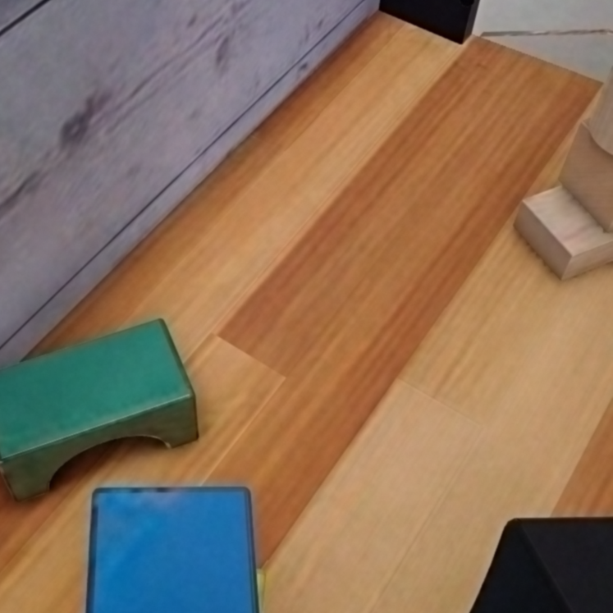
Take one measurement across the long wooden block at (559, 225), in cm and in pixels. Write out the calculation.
Physical span ≈ 3.4 cm
Opposite edges: (533, 195), (596, 267)
Apparent span = sqrt((596 - 533)^2 + (267 - 195)^2) = 96 px
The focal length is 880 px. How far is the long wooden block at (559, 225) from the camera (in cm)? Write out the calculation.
Depth = focal length * physical span / apparent span = 880 * 3.4 / 96 = 31.2 cm
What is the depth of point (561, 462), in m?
0.273
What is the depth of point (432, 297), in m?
0.314
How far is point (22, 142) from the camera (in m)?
0.250
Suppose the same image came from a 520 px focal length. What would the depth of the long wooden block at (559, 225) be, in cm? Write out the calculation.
Depth = focal length * physical span / apparent span = 520 * 3.4 / 96 = 18.4 cm
